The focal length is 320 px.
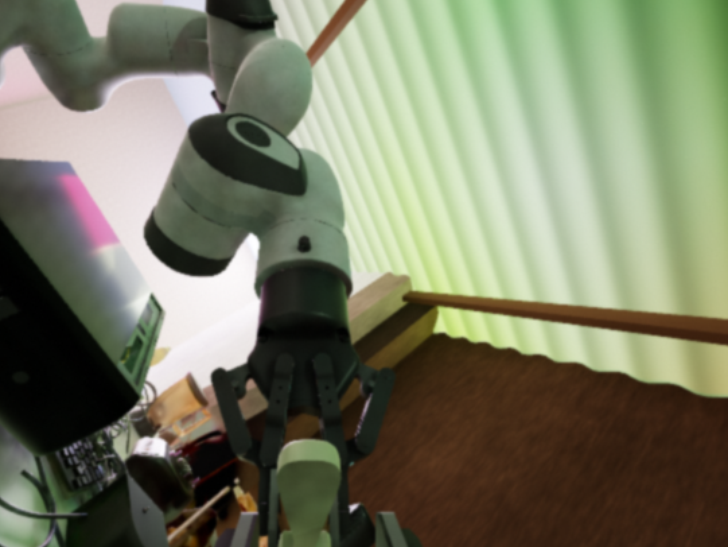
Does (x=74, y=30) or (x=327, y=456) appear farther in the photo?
(x=74, y=30)

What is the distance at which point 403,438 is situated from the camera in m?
1.854

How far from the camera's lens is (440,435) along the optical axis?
5.915 ft

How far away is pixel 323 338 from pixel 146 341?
0.574 meters

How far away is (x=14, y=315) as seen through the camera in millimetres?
332

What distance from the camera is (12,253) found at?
1.078ft

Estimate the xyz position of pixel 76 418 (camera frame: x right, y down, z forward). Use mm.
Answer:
(-439, 218, 399)

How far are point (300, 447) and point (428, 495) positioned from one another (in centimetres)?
172.3

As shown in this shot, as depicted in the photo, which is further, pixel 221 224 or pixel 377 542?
pixel 221 224

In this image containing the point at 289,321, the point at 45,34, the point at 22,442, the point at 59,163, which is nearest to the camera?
the point at 289,321

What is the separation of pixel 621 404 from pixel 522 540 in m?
0.793

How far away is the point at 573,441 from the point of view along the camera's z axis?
1.590 meters

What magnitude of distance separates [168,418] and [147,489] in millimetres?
410

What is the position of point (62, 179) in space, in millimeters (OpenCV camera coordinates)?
(-605, -184, 523)

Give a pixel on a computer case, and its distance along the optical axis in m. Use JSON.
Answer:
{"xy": [20, 383], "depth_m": 0.353}

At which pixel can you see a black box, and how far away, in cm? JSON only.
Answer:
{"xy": [116, 546], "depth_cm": 38.3}

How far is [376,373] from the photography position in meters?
0.240

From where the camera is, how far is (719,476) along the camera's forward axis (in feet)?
4.407

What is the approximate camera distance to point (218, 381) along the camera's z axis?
0.668 feet

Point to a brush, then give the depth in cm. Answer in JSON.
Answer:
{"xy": [303, 540], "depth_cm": 14.3}
